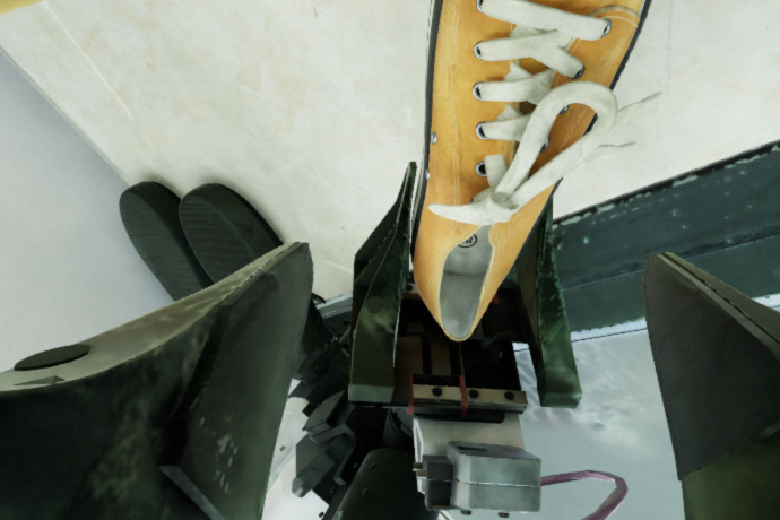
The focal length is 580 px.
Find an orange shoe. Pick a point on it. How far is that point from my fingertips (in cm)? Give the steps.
Where the fingertips would meet: pixel (476, 241), depth ≈ 14.2 cm
Orange shoe: pixel (487, 150), depth ≈ 24.4 cm
Ahead = object depth - fingertip depth = 24.4 - 14.2 = 10.2 cm
Right of the fingertips ≈ 0.7 cm
Down from the fingertips ≈ -4.3 cm
Distance = √(ahead² + right² + down²) = √(10.2² + 0.7² + (-4.3)²) = 11.1 cm
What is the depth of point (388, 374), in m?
0.287
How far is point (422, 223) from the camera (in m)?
0.292
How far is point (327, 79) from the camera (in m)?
0.493
